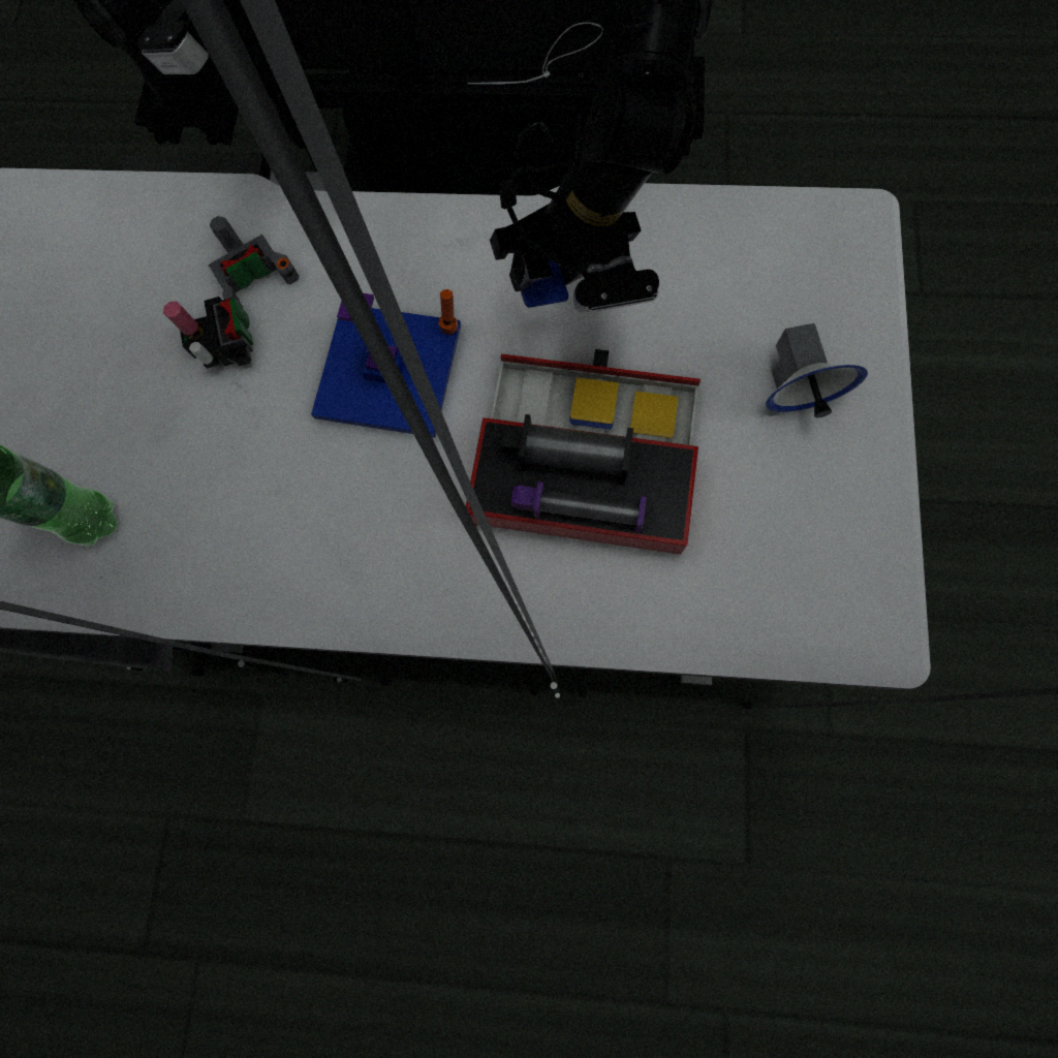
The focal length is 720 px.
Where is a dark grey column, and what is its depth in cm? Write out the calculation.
Position in the image: (570, 449)
Edge pixels: (499, 439), (630, 456)
Apparent size = √((630 − 499)² + (456 − 439)²) = 132 px
True size ≈ 13.5 cm
Depth = focal length × true size ÷ apparent size = 720 × 13.5 ÷ 132 = 73.6 cm
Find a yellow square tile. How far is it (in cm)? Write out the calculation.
Position in the image: (661, 421)
Edge pixels: (632, 411), (675, 417)
Apparent size = √((675 − 632)² + (417 − 411)²) = 43 px
True size ≈ 4.8 cm
Depth = focal length × true size ÷ apparent size = 720 × 4.8 ÷ 43 = 80.4 cm
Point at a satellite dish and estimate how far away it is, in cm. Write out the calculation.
Position in the image: (816, 381)
Edge pixels: (775, 411), (824, 354)
Apparent size = √((824 − 775)² + (411 − 354)²) = 75 px
True size ≈ 7.6 cm
Depth = focal length × true size ÷ apparent size = 720 × 7.6 ÷ 75 = 73.0 cm
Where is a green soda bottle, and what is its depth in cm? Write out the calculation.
Position in the image: (25, 478)
Edge pixels: (37, 528), (62, 476)
Apparent size = √((62 − 37)² + (528 − 476)²) = 58 px
True size ≈ 5.8 cm
Depth = focal length × true size ÷ apparent size = 720 × 5.8 ÷ 58 = 72.0 cm
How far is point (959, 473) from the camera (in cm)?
155.6
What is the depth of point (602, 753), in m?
1.45
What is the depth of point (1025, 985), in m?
1.31
